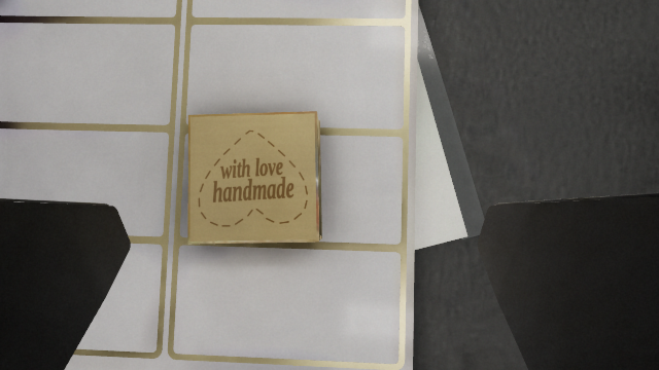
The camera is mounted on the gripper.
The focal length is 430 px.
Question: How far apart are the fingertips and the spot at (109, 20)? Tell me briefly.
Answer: Estimated at 16.9 cm.

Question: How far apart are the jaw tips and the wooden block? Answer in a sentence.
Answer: It measures 7.8 cm.

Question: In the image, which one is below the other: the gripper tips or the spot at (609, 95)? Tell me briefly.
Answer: The gripper tips appear below the spot at (609, 95) in the image.

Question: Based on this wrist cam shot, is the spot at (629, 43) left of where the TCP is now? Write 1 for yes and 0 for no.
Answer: 0

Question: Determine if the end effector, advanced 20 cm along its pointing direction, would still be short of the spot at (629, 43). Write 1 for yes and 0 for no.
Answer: 0

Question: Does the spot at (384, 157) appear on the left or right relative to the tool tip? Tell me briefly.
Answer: Looks like right.

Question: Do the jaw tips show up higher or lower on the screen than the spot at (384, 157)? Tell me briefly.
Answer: In the photo, the jaw tips appear lower than the spot at (384, 157).

